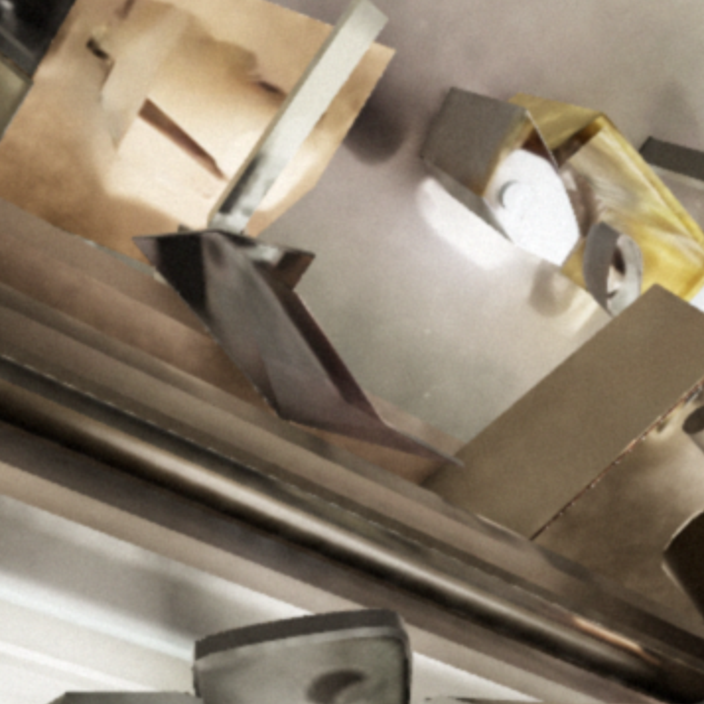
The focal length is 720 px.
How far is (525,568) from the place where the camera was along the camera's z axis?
26.5 centimetres

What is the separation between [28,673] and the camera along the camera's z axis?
0.435 ft

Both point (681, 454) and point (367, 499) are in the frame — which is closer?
point (367, 499)

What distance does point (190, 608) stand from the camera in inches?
5.30

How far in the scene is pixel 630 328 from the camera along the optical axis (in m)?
0.349

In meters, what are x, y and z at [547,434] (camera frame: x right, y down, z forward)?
(0.092, 0.041, 0.340)

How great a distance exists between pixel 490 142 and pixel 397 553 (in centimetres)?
84.9

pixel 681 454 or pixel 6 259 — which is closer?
pixel 6 259

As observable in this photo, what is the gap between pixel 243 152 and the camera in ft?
2.218

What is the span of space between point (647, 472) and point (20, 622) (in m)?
0.341

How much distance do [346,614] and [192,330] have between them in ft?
0.895

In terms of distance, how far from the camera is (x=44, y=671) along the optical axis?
134 millimetres

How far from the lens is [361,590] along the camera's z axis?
167 mm

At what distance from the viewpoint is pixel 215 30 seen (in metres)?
0.633

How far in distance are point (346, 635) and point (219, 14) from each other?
2.136ft

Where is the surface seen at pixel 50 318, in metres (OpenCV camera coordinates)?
(-0.088, -0.009, 0.208)

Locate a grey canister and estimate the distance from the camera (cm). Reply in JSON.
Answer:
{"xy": [486, 142], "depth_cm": 97.7}
